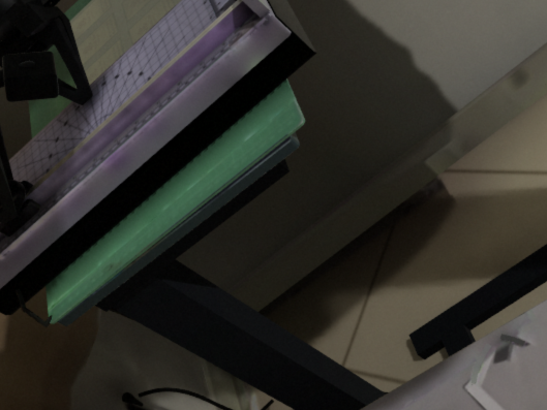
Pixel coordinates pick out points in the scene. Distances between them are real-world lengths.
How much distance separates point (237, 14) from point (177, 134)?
0.386 feet

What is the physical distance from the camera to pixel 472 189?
6.237 feet

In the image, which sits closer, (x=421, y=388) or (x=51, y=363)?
(x=421, y=388)

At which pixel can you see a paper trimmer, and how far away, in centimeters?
[192,95], 80.0 centimeters

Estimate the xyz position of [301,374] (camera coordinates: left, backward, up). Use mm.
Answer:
(-30, -1041, -183)

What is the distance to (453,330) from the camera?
5.704ft

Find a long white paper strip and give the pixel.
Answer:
[489,407]

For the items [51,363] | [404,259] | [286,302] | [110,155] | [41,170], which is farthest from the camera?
[286,302]

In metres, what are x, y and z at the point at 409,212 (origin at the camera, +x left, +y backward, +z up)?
(-0.279, -1.974, -0.015)

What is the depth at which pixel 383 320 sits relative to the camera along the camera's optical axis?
1.88 meters

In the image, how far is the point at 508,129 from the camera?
1.92 meters

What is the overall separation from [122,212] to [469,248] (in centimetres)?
109.8

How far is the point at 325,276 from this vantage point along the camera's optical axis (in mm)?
2037

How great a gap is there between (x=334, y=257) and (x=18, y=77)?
134.9 cm

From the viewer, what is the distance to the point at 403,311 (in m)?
1.86

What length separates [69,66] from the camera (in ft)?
2.85

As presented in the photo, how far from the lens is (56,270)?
891mm

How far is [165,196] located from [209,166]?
0.169 ft

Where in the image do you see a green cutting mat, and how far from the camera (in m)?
[194,193], 0.831 m

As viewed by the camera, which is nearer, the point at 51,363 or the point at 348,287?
the point at 51,363
